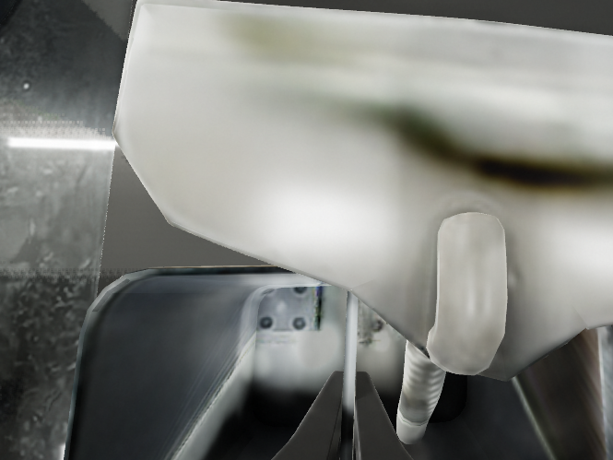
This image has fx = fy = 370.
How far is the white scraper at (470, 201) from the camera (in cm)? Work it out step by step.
Actual size ≈ 7.1 cm
Opposite edges: (457, 374), (484, 20)
Size in pixels = √((484 − 457)² + (374 − 20)²) = 355 px
Depth = focal length × actual size ÷ size in pixels = 370 × 7.1 ÷ 355 = 7.4 cm
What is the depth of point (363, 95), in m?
0.076
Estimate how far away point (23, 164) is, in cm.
24.4
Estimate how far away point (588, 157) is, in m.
0.074
